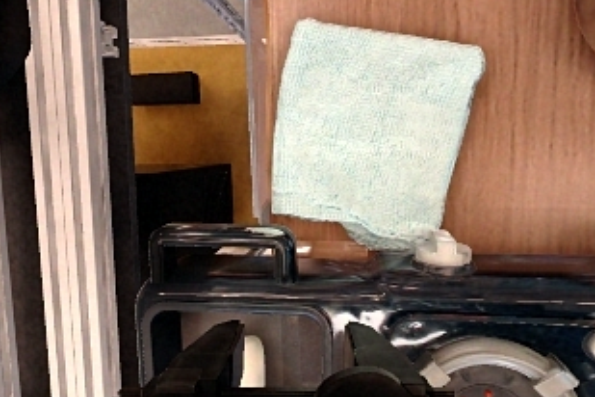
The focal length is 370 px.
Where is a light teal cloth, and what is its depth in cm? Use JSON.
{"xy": [391, 182], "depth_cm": 20.7}
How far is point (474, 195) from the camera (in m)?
0.210
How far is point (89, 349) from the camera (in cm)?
25.9
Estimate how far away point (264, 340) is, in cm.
22.1
